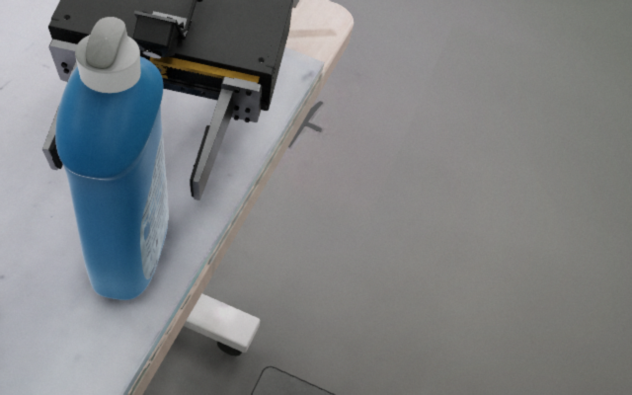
Does the blue bottle seen at (128, 152) lie beyond 82 cm of the camera? (yes/no) -> No.
Does point (67, 39) lie beyond 20 cm of the camera? (yes/no) -> Yes.
Does point (227, 290) lie beyond 300 cm of the camera? (yes/no) -> No.
Does point (333, 229) lie beyond 300 cm of the camera? (yes/no) -> No.
Does point (10, 263) lie beyond 100 cm of the camera? (yes/no) -> No.
Does point (4, 35) lie beyond 100 cm of the camera? (yes/no) -> No.
Depth estimate for point (388, 215), please. -> 137.1 cm.
